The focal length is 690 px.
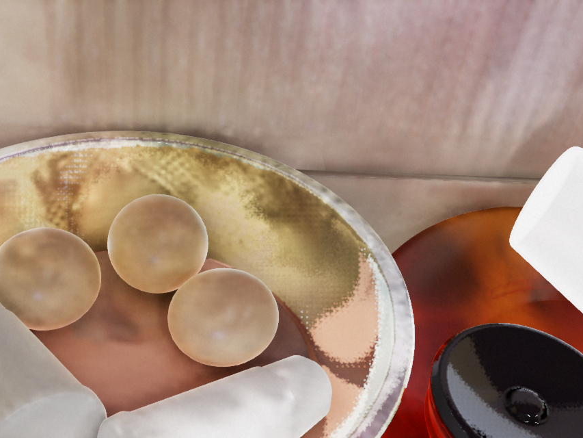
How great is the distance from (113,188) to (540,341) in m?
0.19

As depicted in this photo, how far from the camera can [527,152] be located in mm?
342

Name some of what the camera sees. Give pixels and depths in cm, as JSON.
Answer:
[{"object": "toy egg", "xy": [166, 237], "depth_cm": 26.6}]

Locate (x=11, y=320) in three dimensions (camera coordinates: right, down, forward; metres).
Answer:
(-0.093, 0.034, 0.227)

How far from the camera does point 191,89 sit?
11.61 inches

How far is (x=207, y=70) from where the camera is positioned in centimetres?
29.0

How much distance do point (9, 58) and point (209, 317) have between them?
133 millimetres

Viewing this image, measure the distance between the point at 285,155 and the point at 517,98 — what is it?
112 mm

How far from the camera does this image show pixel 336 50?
0.961 feet

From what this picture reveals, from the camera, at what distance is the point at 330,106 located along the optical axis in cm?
30.9

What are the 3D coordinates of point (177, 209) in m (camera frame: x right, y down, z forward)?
(-0.046, -0.004, 0.274)

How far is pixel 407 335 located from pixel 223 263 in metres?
0.11

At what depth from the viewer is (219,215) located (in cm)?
30.8

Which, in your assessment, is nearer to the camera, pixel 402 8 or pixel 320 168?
pixel 402 8

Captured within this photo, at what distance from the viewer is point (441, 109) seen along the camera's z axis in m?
0.32

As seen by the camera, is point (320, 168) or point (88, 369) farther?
point (320, 168)

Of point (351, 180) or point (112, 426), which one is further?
point (351, 180)

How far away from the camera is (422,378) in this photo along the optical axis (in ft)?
0.93
